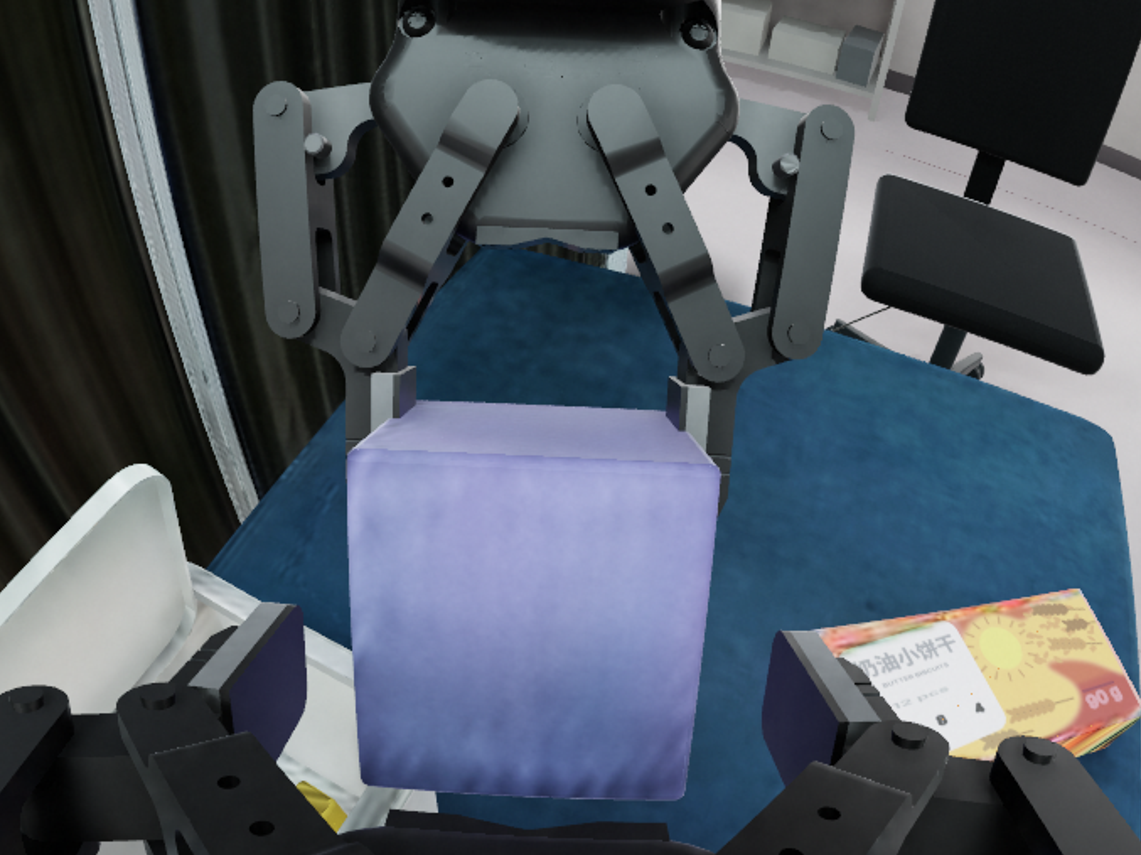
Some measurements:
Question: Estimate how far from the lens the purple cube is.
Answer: Looks like 6.0 in.

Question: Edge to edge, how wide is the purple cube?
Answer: Looks like 2.7 in.

